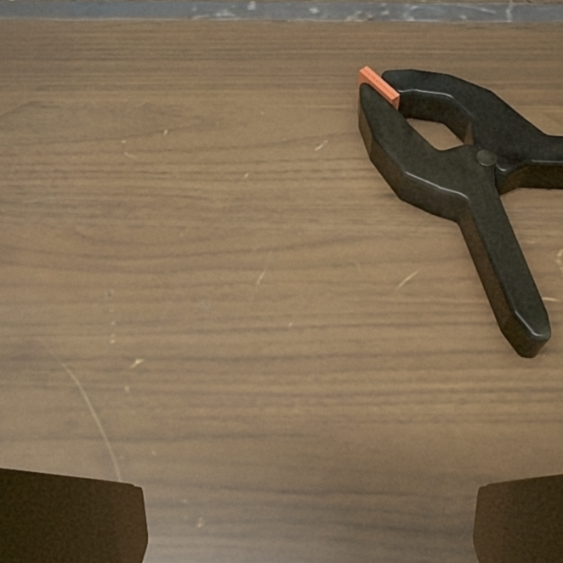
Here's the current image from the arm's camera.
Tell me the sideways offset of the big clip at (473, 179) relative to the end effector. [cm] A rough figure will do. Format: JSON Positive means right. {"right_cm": 7}
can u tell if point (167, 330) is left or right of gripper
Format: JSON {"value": "left"}
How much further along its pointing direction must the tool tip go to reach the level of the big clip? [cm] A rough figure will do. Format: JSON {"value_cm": 21}
